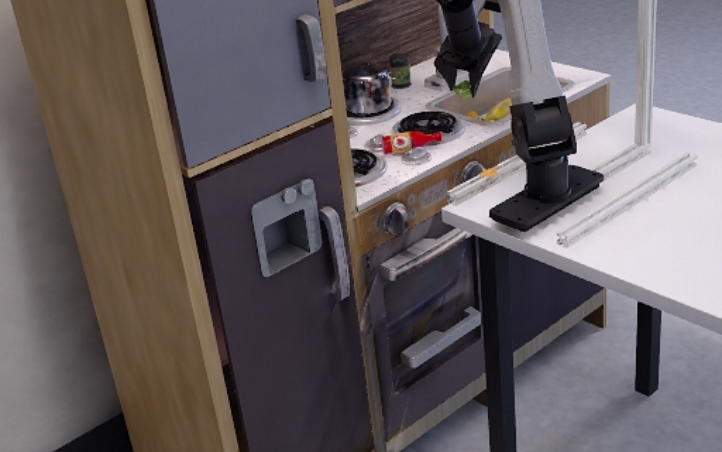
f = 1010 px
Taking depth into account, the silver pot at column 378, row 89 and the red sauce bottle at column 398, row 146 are 0.17 m apart.
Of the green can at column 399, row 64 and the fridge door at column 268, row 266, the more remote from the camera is the green can.
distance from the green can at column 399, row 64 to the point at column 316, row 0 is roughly 0.60 m
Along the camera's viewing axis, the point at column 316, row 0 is 1.45 m out.
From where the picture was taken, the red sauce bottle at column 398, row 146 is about 1.76 m away.
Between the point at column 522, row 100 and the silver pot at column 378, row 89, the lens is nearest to the point at column 522, row 100.
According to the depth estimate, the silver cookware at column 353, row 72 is 1.89 m from the camera.
